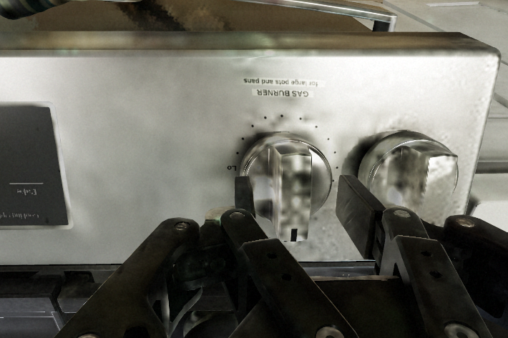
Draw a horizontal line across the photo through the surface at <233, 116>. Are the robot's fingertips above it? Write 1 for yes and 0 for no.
0
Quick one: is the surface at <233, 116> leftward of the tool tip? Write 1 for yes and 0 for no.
1
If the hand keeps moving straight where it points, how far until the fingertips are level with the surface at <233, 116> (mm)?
42 millimetres
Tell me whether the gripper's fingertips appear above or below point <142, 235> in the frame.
above
